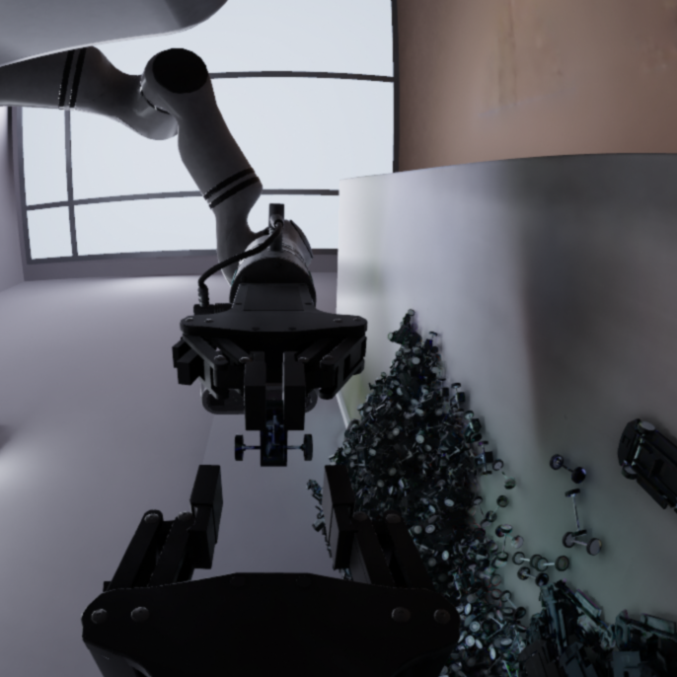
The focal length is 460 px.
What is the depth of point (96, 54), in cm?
35.0
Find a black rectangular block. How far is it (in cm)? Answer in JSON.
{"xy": [274, 419], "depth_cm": 15.8}
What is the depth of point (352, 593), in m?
0.098
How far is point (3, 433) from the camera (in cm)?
110.9
